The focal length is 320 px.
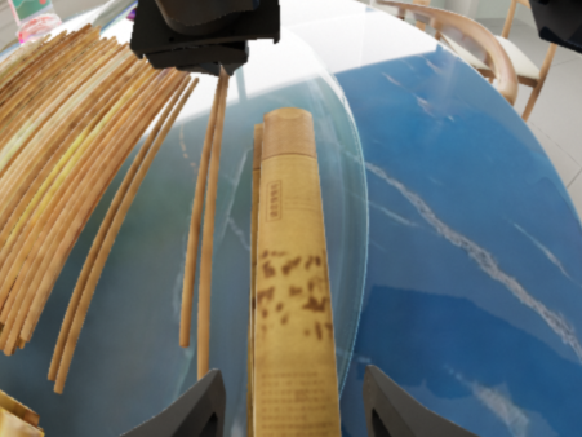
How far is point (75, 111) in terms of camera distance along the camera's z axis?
0.198 m

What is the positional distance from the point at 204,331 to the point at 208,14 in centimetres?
16.4

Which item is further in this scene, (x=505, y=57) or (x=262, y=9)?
(x=505, y=57)

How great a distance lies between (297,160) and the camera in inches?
7.11

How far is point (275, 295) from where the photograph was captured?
0.442ft

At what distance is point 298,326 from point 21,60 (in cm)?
35.4

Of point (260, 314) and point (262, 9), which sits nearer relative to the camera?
point (260, 314)

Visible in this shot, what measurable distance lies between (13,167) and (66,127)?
0.052 metres

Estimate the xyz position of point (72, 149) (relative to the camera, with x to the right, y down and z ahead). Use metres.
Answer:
(-0.156, -0.049, 0.191)

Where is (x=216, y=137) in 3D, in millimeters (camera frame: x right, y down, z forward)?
(-52, -55, 214)

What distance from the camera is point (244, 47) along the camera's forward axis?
197 millimetres

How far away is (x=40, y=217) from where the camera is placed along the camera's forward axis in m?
0.162

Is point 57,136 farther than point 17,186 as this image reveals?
Yes

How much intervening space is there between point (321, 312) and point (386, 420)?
6.3 cm

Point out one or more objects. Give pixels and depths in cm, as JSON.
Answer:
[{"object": "long yellow-brown packet", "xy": [283, 391], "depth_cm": 11.0}, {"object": "dining chair", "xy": [478, 34], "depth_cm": 53.9}, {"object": "tan wooden chopstick", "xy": [189, 268], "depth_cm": 15.5}]

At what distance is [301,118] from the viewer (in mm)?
205

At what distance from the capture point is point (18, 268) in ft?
0.473

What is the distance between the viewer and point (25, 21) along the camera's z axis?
0.304 meters
